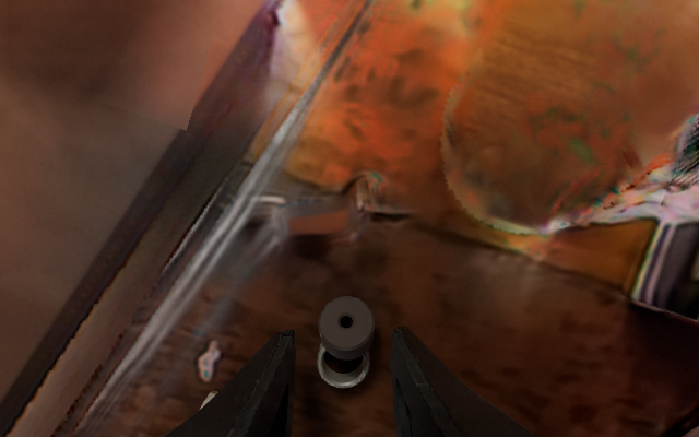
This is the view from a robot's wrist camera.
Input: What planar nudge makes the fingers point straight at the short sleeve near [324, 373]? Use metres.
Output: left 0.006 meters, down 0.017 meters
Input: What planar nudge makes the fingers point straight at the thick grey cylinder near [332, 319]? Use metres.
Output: left 0.003 meters, up 0.004 meters
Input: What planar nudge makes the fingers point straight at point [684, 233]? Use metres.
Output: right 0.108 meters, up 0.028 meters
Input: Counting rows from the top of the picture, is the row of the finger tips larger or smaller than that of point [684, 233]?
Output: larger
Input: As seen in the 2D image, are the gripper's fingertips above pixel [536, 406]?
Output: yes
